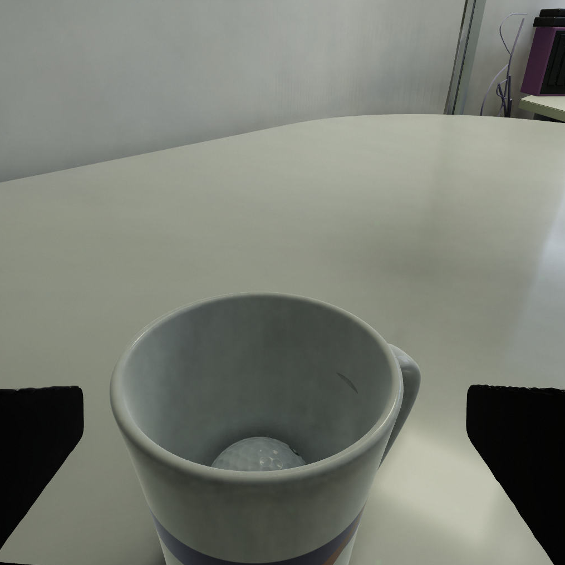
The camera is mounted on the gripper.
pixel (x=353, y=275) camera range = 40.2 centimeters.
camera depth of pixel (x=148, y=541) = 19.1 centimeters.
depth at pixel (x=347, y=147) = 82.9 centimeters.
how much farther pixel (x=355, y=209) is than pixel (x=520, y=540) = 35.2 centimeters.
